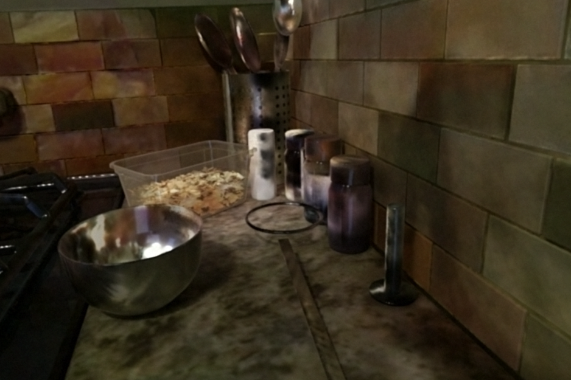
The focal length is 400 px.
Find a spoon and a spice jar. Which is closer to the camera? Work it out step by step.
Spoon: pixel (216, 46), depth ≈ 60.1 cm
Spice jar: pixel (349, 170), depth ≈ 40.0 cm
Depths: 40.0 < 60.1
Closer to the camera: spice jar
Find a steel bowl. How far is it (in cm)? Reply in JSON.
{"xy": [97, 256], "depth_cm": 39.0}
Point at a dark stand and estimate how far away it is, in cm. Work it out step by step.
Location: (394, 290)
Opposite edges: (392, 203), (392, 306)
Apparent size = 306 - 203 = 103 px
Real size ≈ 8.6 cm
Distance from the camera = focal length * real size / apparent size = 400 * 8.6 / 103 = 33.4 cm
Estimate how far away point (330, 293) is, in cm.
35.6
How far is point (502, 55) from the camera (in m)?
0.246
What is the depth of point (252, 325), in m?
0.319
